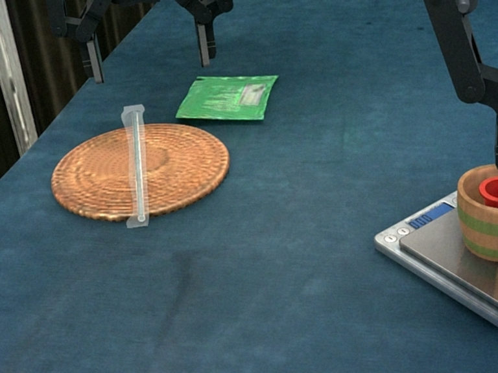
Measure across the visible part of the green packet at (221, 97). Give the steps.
Physical size: about 8.4 cm
Opposite edges: (185, 97), (267, 97)
Apparent size = 267 - 185 = 82 px
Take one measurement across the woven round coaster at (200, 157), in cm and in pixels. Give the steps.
Physical size: about 7.2 cm
Opposite edges: (146, 171), (228, 167)
Apparent size = sqrt((228 - 146)^2 + (171 - 167)^2) = 82 px
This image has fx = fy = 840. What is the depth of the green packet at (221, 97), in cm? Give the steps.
Depth = focal length * physical size / apparent size = 840 * 8.4 / 82 = 86.0 cm
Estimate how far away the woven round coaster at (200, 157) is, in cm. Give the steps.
Depth = focal length * physical size / apparent size = 840 * 7.2 / 82 = 73.8 cm
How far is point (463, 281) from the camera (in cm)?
54.8
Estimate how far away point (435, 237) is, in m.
0.590
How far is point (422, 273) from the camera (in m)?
0.575
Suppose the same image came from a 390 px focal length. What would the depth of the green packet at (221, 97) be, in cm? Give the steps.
Depth = focal length * physical size / apparent size = 390 * 8.4 / 82 = 40.0 cm
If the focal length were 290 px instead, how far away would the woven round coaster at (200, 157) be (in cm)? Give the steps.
Depth = focal length * physical size / apparent size = 290 * 7.2 / 82 = 25.5 cm
